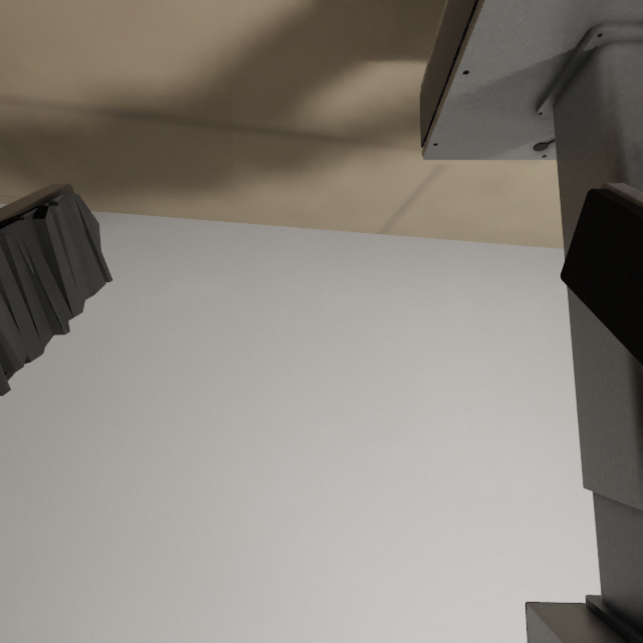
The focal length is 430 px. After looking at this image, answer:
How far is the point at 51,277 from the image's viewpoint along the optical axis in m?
0.074

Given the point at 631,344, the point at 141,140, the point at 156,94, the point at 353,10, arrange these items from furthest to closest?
the point at 141,140 > the point at 156,94 > the point at 353,10 > the point at 631,344

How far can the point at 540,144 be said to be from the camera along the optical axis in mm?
869

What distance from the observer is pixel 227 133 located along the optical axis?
156.5 centimetres

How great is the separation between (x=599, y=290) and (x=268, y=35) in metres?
1.306

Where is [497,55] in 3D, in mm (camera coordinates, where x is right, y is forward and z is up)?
(264, 646, 398)

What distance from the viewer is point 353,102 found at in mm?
1394

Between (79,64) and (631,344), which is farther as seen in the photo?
(79,64)

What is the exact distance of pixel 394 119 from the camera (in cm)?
147.3

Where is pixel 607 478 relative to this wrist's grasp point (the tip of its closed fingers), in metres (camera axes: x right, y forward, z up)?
(0.384, 0.496, -0.230)

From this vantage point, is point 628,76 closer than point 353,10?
Yes

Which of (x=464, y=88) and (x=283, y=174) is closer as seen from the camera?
(x=464, y=88)

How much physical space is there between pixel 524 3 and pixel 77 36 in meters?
1.135

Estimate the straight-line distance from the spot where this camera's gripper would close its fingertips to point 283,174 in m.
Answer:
1.883

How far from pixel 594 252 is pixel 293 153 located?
68.74 inches

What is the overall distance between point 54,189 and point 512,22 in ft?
2.323

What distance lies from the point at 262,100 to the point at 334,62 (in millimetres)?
280

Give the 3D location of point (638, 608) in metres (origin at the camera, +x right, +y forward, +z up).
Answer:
(0.393, 0.535, -0.356)

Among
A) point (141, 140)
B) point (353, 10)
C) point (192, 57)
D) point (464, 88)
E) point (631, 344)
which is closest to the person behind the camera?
point (631, 344)

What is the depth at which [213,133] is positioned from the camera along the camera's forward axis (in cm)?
156.6

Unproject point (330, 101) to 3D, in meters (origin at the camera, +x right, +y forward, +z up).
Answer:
(0.028, 1.390, 0.708)

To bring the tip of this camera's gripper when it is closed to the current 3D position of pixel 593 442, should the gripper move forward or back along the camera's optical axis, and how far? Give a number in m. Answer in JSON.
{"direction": "forward", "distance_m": 0.527}

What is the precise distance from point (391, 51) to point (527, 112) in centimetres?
57.4

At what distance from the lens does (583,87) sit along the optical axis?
647 mm

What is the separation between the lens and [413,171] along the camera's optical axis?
182.0cm

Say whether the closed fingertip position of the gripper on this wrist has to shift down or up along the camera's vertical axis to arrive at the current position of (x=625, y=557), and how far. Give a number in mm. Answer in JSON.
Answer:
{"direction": "down", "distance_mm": 323}

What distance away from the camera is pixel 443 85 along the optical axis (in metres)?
0.749
